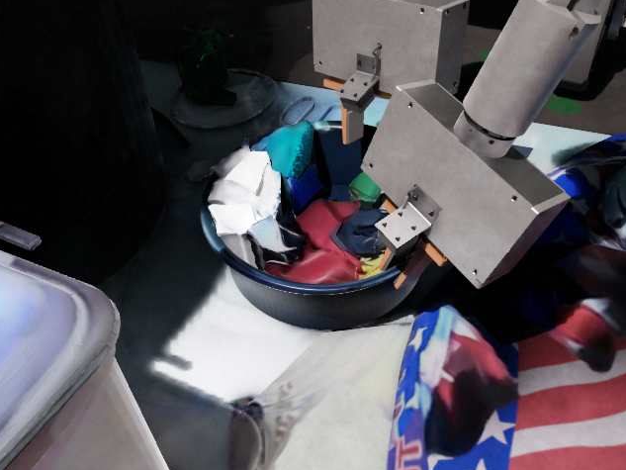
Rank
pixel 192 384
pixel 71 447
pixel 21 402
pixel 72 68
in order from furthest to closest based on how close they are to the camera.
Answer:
pixel 192 384, pixel 72 68, pixel 71 447, pixel 21 402

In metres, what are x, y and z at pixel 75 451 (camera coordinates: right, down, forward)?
(-0.128, 0.117, 0.308)

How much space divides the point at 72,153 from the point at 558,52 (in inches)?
16.17

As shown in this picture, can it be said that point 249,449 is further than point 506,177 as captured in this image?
Yes

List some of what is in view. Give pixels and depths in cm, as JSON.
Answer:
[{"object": "scissors", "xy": [304, 115], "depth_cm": 82.6}, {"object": "clear round lid", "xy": [243, 108], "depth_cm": 86.0}, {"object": "dark round container", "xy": [317, 304], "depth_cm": 53.1}]

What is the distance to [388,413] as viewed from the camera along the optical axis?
505 millimetres

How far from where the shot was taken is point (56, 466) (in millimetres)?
297

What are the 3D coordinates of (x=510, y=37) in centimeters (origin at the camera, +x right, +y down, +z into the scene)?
(12.1, -12.1, 35.0)

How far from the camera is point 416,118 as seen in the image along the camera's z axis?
42.5 cm

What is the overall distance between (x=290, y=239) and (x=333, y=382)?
0.475 feet

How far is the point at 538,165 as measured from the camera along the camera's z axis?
718 millimetres

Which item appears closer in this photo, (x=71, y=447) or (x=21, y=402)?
(x=21, y=402)

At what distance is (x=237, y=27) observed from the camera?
1044 mm

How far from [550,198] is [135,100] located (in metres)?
0.424

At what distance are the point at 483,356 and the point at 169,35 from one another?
2.702ft

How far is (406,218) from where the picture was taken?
1.459 feet

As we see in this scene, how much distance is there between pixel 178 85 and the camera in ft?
3.037

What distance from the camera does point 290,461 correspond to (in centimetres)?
48.3
